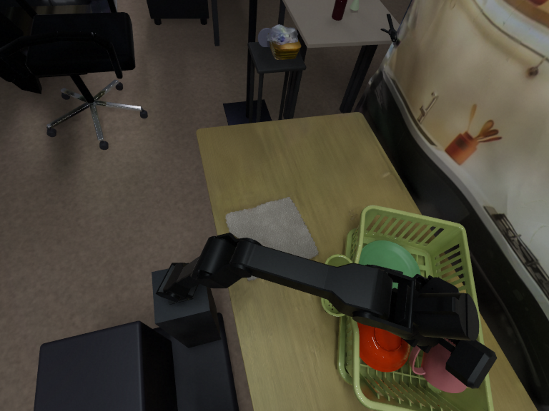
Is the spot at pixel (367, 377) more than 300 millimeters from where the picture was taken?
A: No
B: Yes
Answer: B: Yes
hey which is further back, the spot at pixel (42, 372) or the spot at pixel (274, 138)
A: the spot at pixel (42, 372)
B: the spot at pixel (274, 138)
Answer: B: the spot at pixel (274, 138)
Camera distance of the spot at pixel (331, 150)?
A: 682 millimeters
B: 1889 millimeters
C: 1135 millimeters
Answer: C: 1135 millimeters
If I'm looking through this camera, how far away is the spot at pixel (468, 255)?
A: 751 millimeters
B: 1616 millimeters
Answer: A: 751 millimeters
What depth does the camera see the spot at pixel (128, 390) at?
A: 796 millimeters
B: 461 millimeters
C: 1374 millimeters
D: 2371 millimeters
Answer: A: 796 millimeters
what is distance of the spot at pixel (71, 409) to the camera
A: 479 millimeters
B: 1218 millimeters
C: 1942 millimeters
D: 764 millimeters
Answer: D: 764 millimeters
